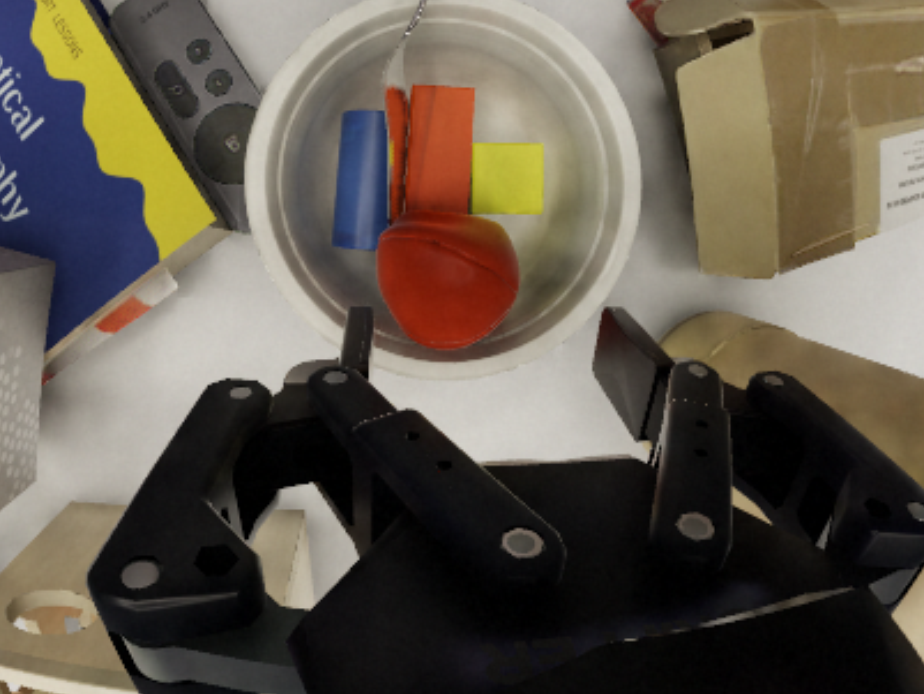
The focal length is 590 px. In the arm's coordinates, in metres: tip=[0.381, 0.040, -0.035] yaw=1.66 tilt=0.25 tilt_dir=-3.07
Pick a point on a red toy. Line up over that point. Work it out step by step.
Red toy: pixel (425, 293)
Where the gripper would land: (462, 306)
Error right in the image ≈ -0.014 m
Error up in the image ≈ 0.004 m
Image right, in the arm's axes = (cos(yaw), sin(yaw)) = (cos(1.66), sin(1.66)) = (-0.089, 0.996)
Image up, in the arm's axes = (-sin(yaw), cos(yaw)) = (-0.996, -0.089)
Move = error right × image right + error up × image up = -0.014 × (-0.089, 0.996) + 0.004 × (-0.996, -0.089) = (-0.003, -0.014) m
Goal = tip + move = (0.381, 0.040) + (-0.003, -0.014) = (0.378, 0.026) m
Distance to move = √((-0.003)² + (-0.014)²) = 0.014 m
Lined up before the move (within 0.02 m)? 0.014 < 0.02, so yes
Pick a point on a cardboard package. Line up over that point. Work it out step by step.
Cardboard package: pixel (853, 134)
Where the gripper would land: (462, 306)
Error right in the image ≈ 0.196 m
Error up in the image ≈ 0.082 m
Image right, in the arm's axes = (cos(yaw), sin(yaw)) = (cos(1.66), sin(1.66)) = (-0.089, 0.996)
Image up, in the arm's axes = (-sin(yaw), cos(yaw)) = (-0.996, -0.089)
Move = error right × image right + error up × image up = 0.196 × (-0.089, 0.996) + 0.082 × (-0.996, -0.089) = (-0.099, 0.188) m
Goal = tip + move = (0.381, 0.040) + (-0.099, 0.188) = (0.282, 0.228) m
Distance to move = √((-0.099)² + 0.188²) = 0.212 m
Lined up before the move (within 0.02 m)? 0.212 ≥ 0.02, so no
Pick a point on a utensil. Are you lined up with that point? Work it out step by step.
Utensil: pixel (399, 109)
Where the gripper would land: (462, 306)
Error right in the image ≈ -0.022 m
Error up in the image ≈ 0.074 m
Image right, in the arm's axes = (cos(yaw), sin(yaw)) = (cos(1.66), sin(1.66)) = (-0.089, 0.996)
Image up, in the arm's axes = (-sin(yaw), cos(yaw)) = (-0.996, -0.089)
Move = error right × image right + error up × image up = -0.022 × (-0.089, 0.996) + 0.074 × (-0.996, -0.089) = (-0.072, -0.028) m
Goal = tip + move = (0.381, 0.040) + (-0.072, -0.028) = (0.309, 0.012) m
Distance to move = √((-0.072)² + (-0.028)²) = 0.077 m
Lined up (within 0.02 m)? 0.077 ≥ 0.02, so no
